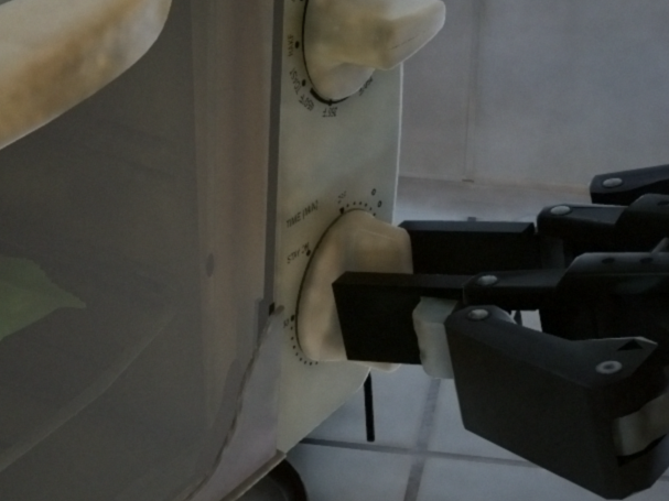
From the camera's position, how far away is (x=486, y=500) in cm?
63.9

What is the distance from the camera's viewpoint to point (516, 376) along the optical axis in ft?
1.686

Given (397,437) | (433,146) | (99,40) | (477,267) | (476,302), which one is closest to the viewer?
(99,40)

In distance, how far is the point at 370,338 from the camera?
1.896 ft

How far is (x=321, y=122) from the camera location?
57.7 centimetres

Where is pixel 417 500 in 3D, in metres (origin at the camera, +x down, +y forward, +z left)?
(0.067, 0.639, -0.022)

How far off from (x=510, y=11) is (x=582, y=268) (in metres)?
0.233

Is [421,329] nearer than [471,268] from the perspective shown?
Yes

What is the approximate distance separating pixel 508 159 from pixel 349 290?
217mm

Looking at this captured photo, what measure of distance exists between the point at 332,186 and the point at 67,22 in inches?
7.26

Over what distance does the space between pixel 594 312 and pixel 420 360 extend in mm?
53

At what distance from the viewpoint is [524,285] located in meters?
0.545

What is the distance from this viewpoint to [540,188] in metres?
0.785

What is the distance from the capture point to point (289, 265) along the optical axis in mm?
583

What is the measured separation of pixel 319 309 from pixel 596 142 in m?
0.204

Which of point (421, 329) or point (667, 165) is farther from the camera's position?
point (667, 165)

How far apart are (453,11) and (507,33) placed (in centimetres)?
1.9

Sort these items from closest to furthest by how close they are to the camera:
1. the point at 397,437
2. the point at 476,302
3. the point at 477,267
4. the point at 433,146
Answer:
1. the point at 476,302
2. the point at 477,267
3. the point at 397,437
4. the point at 433,146

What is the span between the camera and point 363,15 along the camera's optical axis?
0.556 m

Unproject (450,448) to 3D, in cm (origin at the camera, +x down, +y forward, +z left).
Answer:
(5.5, 66.1, -3.2)

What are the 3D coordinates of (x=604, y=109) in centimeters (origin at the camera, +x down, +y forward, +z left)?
(-4.6, 76.7, -8.7)

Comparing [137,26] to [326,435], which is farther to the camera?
[326,435]

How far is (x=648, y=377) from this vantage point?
1.639 feet
